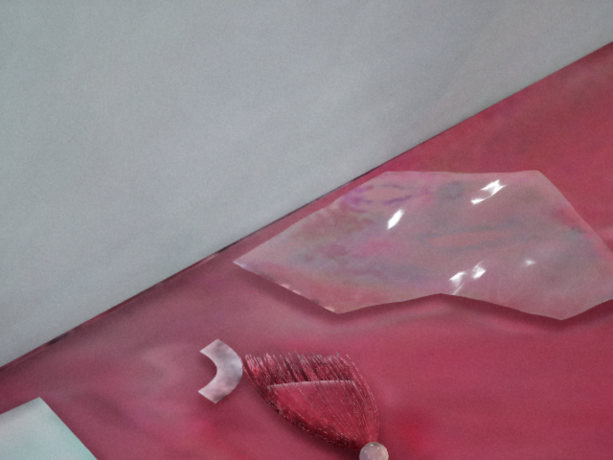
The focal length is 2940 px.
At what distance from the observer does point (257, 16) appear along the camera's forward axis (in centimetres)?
104.1

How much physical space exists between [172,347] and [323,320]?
0.06 m

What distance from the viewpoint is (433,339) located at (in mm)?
1057

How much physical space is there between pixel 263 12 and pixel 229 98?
0.111 feet

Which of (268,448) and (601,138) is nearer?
(268,448)

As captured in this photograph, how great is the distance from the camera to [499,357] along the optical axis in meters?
1.05

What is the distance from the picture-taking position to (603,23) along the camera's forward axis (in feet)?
3.85

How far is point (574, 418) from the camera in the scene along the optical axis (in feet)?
3.36

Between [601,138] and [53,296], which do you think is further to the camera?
[601,138]

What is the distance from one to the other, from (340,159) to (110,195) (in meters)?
0.11

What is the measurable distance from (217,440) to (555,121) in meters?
0.22

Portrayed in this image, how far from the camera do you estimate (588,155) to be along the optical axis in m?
1.14

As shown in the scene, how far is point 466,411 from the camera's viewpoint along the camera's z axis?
102.8 cm

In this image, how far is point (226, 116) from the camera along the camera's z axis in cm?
105.6

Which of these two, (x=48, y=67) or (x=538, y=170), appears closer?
(x=48, y=67)

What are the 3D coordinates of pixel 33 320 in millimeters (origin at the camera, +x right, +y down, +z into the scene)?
(-97, 32, 1042)

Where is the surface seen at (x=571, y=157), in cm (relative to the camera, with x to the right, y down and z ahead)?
(10.2, -2.8, 113.6)
